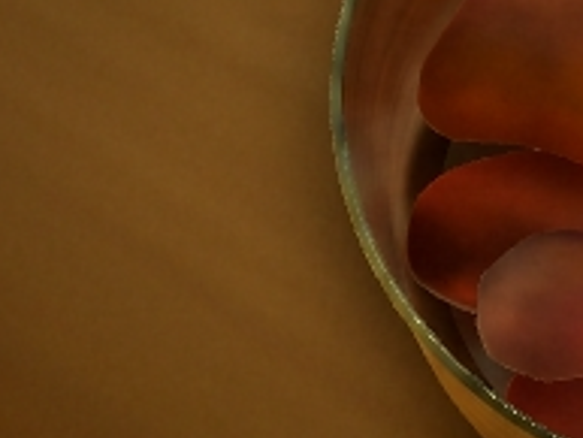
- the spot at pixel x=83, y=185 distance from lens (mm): 168
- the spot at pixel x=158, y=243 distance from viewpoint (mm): 164
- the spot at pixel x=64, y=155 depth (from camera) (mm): 170
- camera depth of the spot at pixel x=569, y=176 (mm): 147
